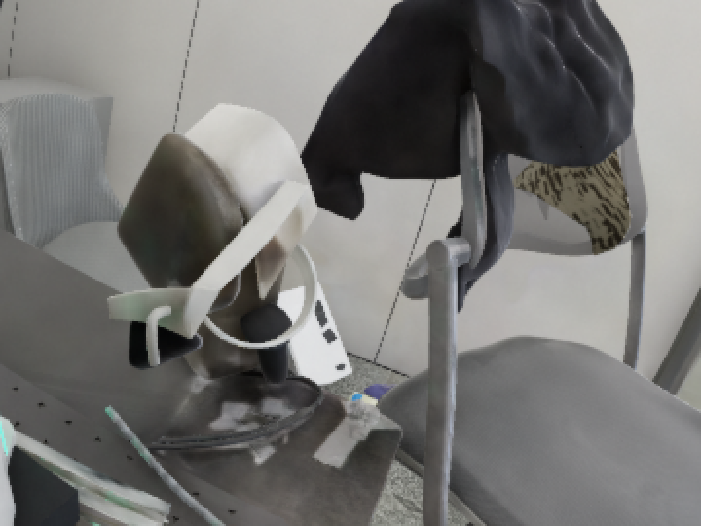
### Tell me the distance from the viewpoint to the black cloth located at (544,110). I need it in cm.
44.6

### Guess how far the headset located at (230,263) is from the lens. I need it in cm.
29.4

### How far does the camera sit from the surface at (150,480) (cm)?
32.5

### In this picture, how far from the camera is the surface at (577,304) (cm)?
181.0

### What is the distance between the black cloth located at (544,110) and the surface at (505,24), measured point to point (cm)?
8.0

